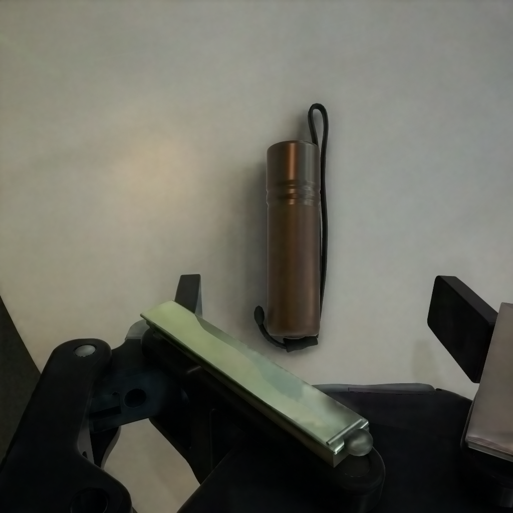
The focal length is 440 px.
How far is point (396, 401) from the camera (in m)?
0.096
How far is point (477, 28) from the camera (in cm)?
24.8
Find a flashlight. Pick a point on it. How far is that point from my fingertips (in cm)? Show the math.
Where the fingertips would meet: at (313, 284), depth ~ 17.3 cm
Flashlight: at (304, 273), depth ~ 19.8 cm
Forward = object depth - fingertip depth = 19.8 - 17.3 = 2.5 cm
Right of the fingertips ~ -0.1 cm
Down from the fingertips ~ -0.4 cm
Straight-line distance = sqrt(forward**2 + right**2 + down**2) = sqrt(2.5**2 + (-0.1)**2 + (-0.4)**2) = 2.5 cm
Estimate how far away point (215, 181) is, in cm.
22.8
